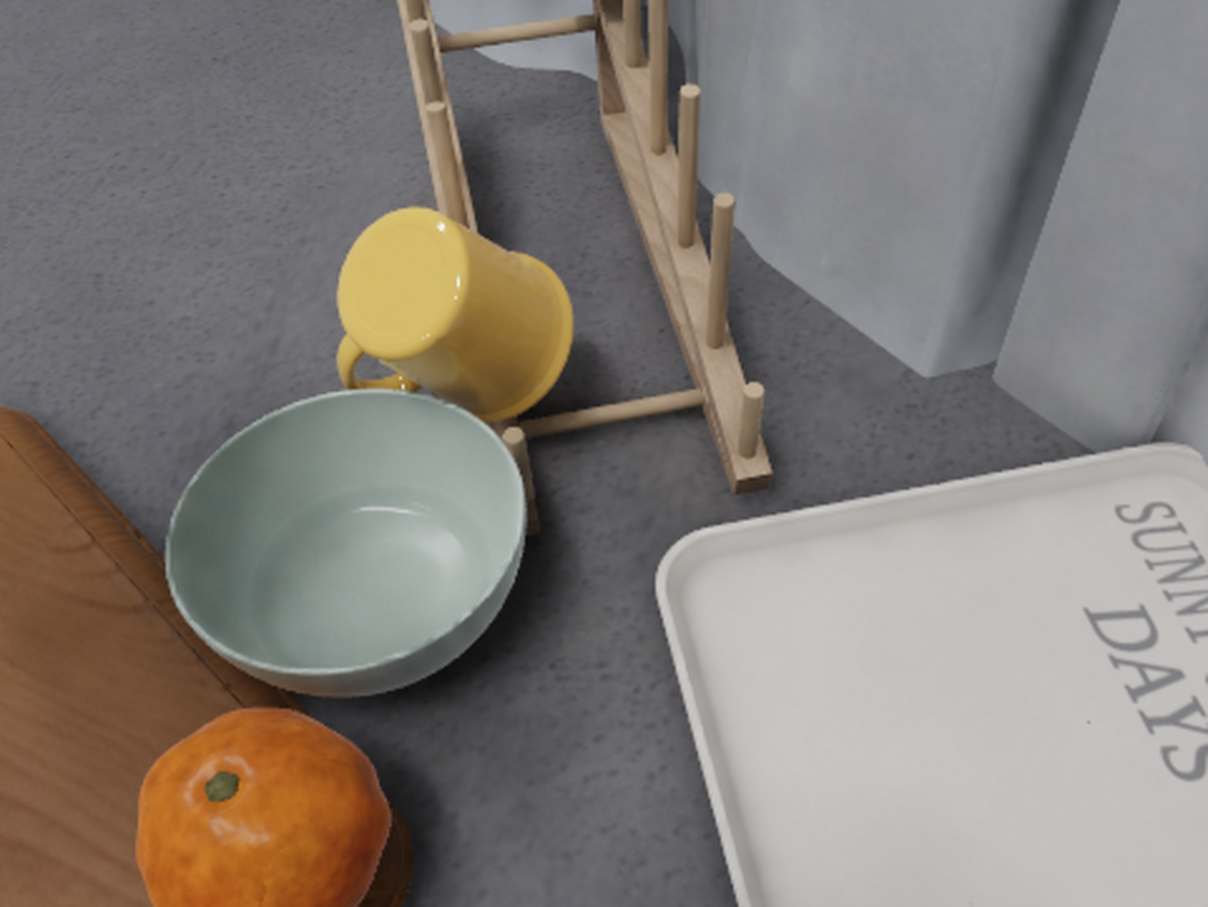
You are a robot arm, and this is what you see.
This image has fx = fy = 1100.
Which one is farther, camera-wise: the orange near 262,835 or the wooden dish rack near 732,420?
The wooden dish rack
What's the actual width of the green bowl near 340,591?
~13.9 cm
How far is the green bowl near 340,591 from where the picture was taken?
~46.6 cm
Give the depth of the yellow mug near 470,345 relative to the camera.
~43.0 cm
